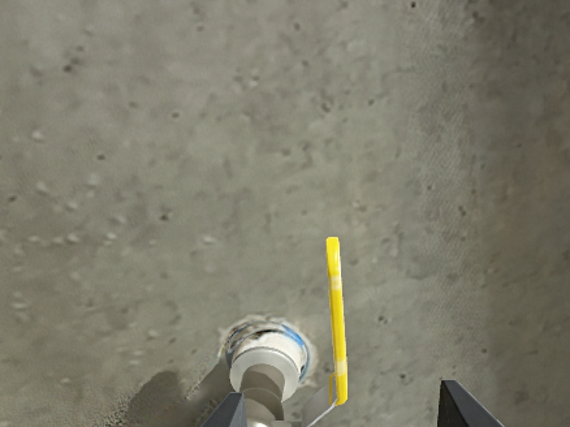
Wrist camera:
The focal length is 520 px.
How far are the yellow tap handle at [336, 388] and pixel [267, 419] from each other?
1: 1.4 inches
2: 0.9 inches
3: 2.2 inches
1
How far are pixel [236, 414] and pixel [452, 388] from each other?
1: 1.1 inches
2: 1.6 inches
2
How far are pixel [301, 350] and pixel [223, 419] from each other?
1: 3.8 inches
2: 5.7 inches
3: 8.5 inches
2
How far are pixel [237, 387] and pixel [223, 408] from each other?
1: 9.3 inches
2: 5.3 inches
2
distance from camera to pixel [267, 419]?
1: 15.6 inches
2: 7.7 inches
2
